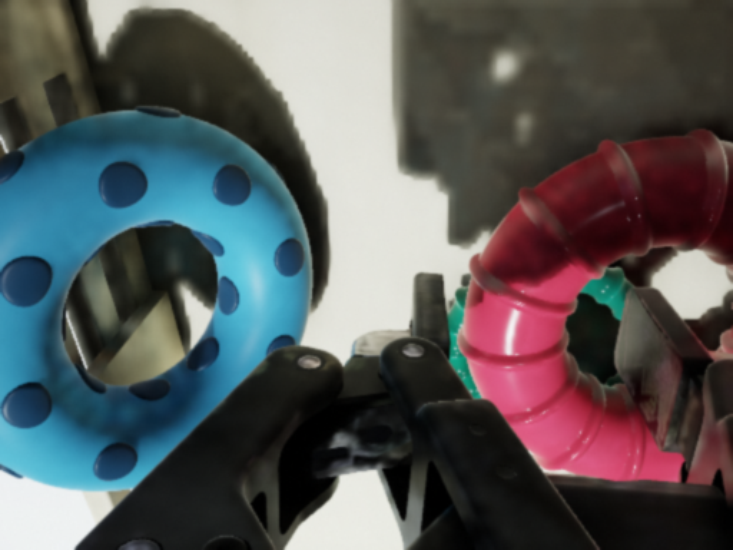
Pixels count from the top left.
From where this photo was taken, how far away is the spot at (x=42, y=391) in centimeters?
14.7 centimetres.
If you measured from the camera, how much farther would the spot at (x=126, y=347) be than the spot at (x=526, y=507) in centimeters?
12.1 centimetres.
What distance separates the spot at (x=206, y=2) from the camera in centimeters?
17.5 centimetres.
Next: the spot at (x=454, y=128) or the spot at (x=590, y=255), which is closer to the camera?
The spot at (x=590, y=255).
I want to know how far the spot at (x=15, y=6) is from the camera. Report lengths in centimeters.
16.2 centimetres.
